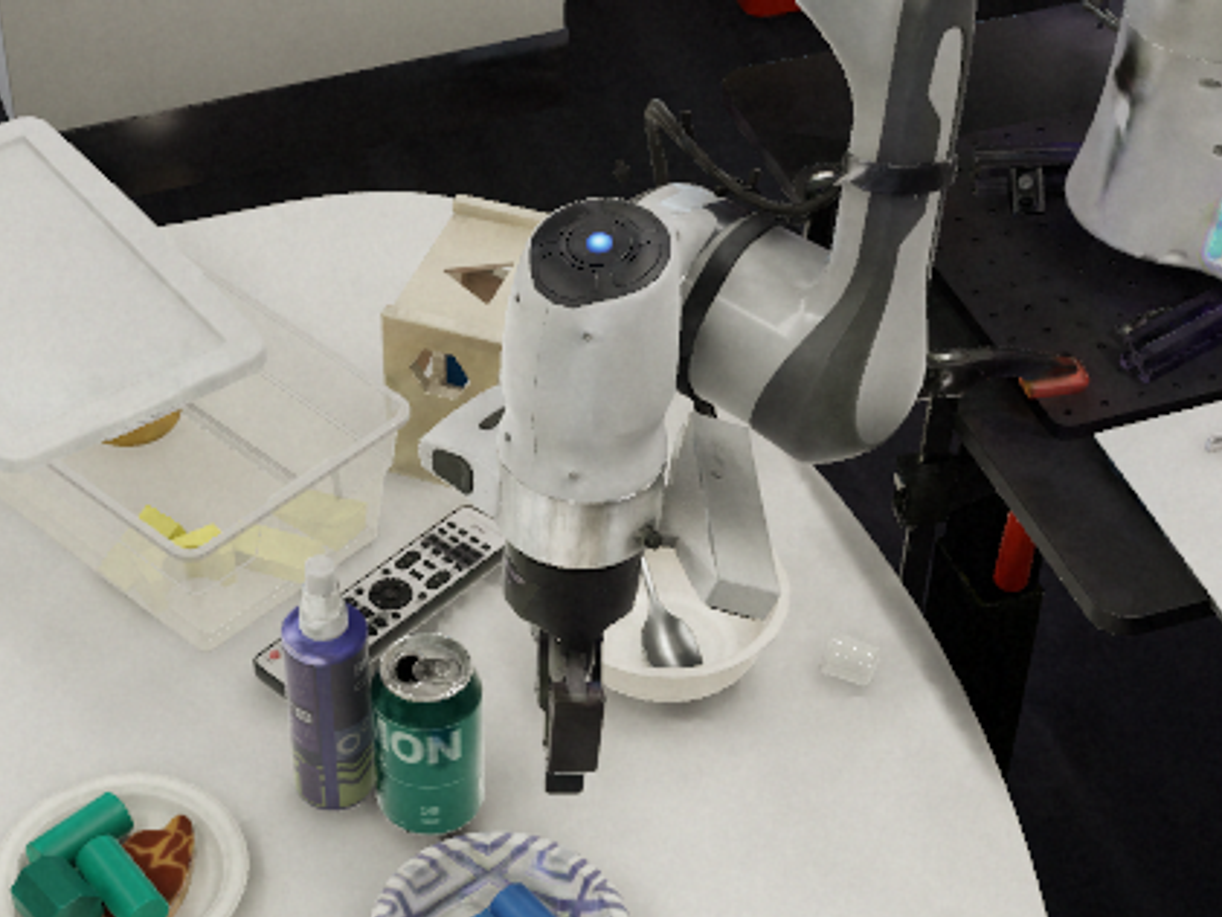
In reality, the green soda can is 0.2 feet wide.
From where the picture was taken, the blue cylinder near (529, 909) is about 5.1 feet away.
From the lens, the green soda can is about 5.1 feet away.
